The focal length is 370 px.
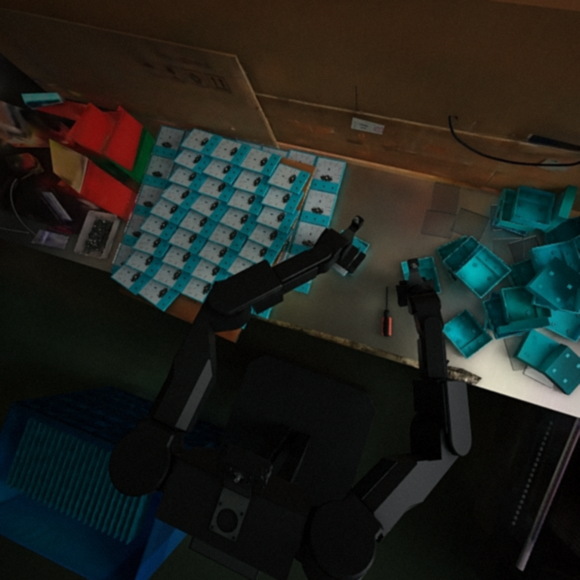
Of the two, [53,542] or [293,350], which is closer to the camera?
[53,542]

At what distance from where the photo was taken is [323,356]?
6.163 feet

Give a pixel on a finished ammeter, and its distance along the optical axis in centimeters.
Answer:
(140, 245), 123.3 centimeters

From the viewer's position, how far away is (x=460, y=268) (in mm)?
1072

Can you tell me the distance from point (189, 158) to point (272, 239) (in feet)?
1.381

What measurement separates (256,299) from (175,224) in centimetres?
55.9

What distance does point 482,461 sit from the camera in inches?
66.59

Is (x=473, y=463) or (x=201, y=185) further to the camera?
(x=473, y=463)

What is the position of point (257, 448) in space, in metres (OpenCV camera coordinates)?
(-0.143, 0.705, 1.630)

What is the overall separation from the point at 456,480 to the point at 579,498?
627 millimetres

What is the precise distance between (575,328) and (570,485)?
0.511 meters

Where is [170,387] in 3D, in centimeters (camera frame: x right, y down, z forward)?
(-25.0, 20.3, 76.4)

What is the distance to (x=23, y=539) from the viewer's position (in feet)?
4.473

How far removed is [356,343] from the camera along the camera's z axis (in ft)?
3.742

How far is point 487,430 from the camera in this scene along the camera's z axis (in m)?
1.707

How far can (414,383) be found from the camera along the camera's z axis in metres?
0.903

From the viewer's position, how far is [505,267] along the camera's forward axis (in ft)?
3.356

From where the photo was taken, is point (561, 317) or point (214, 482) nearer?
point (214, 482)
